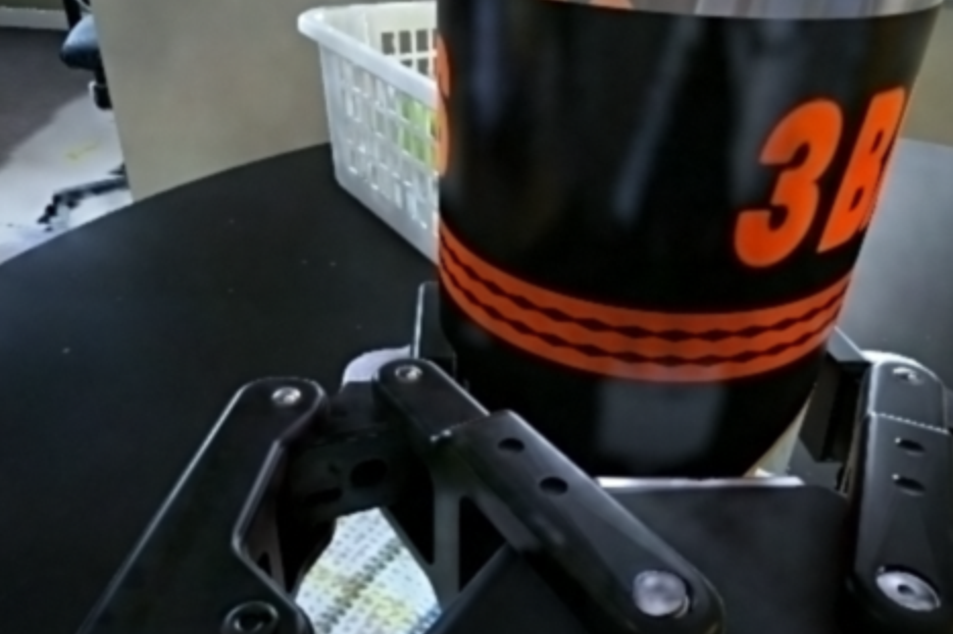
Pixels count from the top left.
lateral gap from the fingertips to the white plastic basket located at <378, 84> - Left by 9 centimetres.
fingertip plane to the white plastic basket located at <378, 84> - 40 centimetres.
